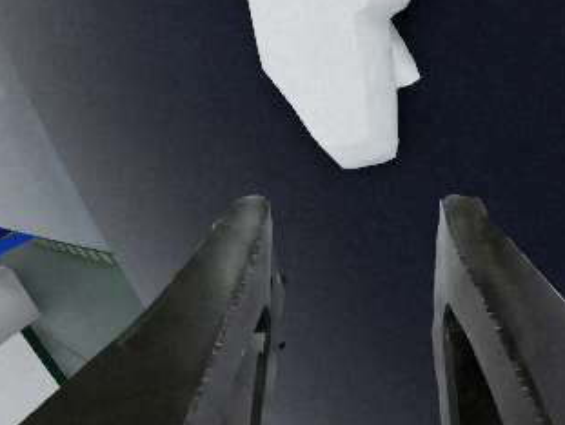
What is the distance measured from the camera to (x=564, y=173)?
0.165 metres

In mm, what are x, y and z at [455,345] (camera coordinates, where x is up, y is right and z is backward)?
(-17, 21, -80)

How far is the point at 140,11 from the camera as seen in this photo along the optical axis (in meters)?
0.265

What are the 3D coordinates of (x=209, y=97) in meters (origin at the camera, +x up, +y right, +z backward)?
(0.046, -0.029, -0.264)

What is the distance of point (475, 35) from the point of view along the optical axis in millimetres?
160

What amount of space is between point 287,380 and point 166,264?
0.335 feet

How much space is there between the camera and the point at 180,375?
51 millimetres

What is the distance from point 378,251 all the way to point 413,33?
3.71 inches

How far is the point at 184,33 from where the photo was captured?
0.251 meters

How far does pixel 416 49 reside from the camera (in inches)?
6.93

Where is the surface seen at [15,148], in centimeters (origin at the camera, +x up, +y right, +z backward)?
(5.1, -23.6, -55.6)

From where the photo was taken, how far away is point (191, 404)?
49 millimetres

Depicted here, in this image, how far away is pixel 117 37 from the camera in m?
0.292

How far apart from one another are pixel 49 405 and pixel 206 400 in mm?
12

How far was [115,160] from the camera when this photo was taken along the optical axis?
37.4 centimetres
